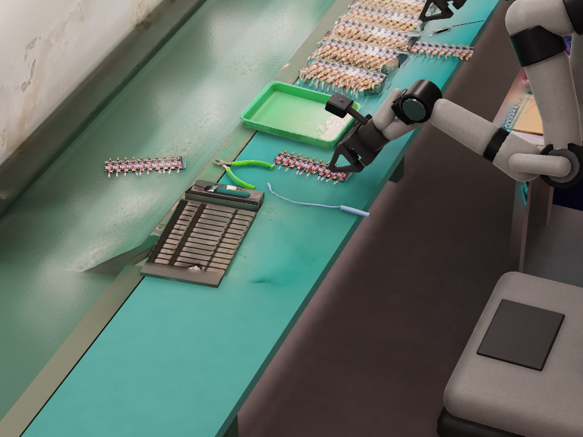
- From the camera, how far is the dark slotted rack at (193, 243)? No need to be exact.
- 2.7 metres.
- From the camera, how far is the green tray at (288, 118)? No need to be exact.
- 3.0 metres.
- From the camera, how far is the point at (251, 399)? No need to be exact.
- 3.4 metres.
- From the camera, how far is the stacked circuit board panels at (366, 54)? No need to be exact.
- 3.1 metres.
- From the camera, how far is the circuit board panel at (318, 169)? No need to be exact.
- 2.9 metres.
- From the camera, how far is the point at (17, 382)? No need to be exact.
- 2.4 metres.
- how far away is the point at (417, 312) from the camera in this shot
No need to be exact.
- The point at (417, 312) sits about 3.6 metres away.
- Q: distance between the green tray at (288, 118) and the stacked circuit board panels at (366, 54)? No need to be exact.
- Roughly 0.3 metres in a straight line.
